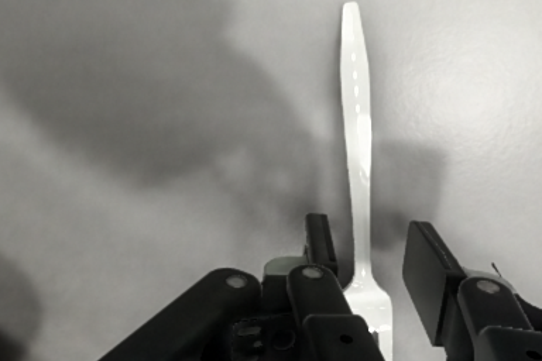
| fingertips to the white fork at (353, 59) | Left 0.6 centimeters / up 6.0 centimeters / forward 0.8 centimeters |
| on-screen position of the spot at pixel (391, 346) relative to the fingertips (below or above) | Below |
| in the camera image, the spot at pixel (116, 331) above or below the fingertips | Below |
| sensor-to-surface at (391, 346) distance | 18.9 centimeters |
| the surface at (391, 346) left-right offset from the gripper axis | Right 1.5 centimeters |
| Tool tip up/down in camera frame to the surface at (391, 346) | Down |
